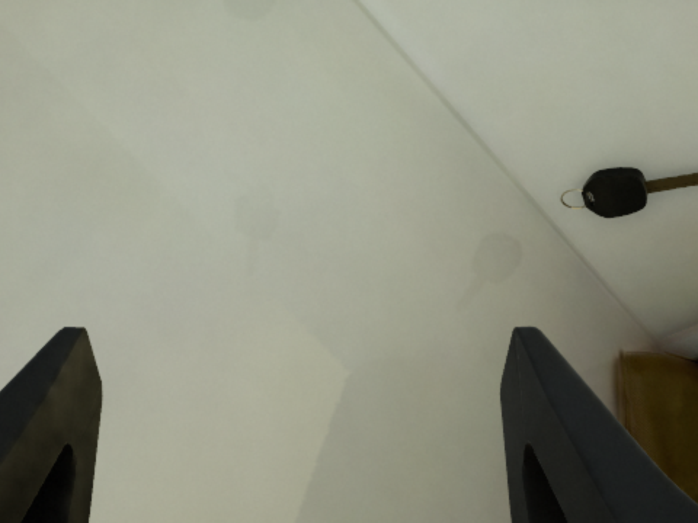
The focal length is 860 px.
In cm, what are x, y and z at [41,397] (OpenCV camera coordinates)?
(-3.4, 1.5, 9.5)

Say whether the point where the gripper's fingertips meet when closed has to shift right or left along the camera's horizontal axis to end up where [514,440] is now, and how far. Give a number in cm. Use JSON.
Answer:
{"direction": "right", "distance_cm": 2.8}

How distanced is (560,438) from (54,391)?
57mm

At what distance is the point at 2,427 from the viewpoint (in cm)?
8.9

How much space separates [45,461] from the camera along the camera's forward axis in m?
0.097

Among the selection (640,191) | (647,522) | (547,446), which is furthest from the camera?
(640,191)

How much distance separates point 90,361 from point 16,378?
16 mm

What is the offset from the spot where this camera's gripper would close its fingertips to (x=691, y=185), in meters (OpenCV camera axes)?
(0.210, -0.058, 0.403)

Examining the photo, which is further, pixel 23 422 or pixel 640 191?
pixel 640 191

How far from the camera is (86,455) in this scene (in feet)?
0.369

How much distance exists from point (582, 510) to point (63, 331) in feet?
0.216

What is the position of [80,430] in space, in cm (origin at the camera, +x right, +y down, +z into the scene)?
(-3.4, 2.2, 11.0)

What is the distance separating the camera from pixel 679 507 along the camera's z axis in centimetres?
8.0

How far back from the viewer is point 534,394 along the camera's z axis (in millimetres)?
103

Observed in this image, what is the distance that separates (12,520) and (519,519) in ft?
0.201

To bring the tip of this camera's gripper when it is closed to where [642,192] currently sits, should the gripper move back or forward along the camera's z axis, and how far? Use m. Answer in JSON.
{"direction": "forward", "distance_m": 0.412}

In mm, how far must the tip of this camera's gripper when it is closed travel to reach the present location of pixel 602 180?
451

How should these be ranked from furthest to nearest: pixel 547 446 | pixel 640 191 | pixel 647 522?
pixel 640 191 → pixel 547 446 → pixel 647 522

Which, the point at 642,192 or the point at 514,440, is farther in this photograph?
the point at 642,192

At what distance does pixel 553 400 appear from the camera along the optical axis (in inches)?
3.79

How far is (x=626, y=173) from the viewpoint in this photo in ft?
1.736

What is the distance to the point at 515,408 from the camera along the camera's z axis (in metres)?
0.113

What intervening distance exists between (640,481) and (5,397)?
0.221ft

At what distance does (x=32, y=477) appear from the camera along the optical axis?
9.3 cm

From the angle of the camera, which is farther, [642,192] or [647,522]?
[642,192]

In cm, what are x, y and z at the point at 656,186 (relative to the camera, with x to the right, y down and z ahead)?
(18.6, -4.5, 53.0)
